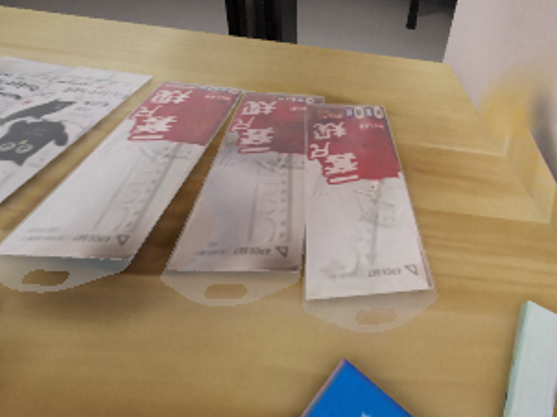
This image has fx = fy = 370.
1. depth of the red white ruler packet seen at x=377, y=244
260 mm.
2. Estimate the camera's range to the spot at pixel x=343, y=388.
203 mm.
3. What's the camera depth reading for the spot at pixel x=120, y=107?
397 mm.
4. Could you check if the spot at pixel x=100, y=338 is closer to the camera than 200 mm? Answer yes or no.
No.
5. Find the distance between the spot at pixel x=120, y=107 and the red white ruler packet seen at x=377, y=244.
280 mm.
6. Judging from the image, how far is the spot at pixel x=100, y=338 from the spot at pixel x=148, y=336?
23 mm.
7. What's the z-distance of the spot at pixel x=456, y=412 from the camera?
197 mm.
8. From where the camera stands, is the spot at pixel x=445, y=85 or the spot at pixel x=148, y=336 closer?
The spot at pixel x=148, y=336.
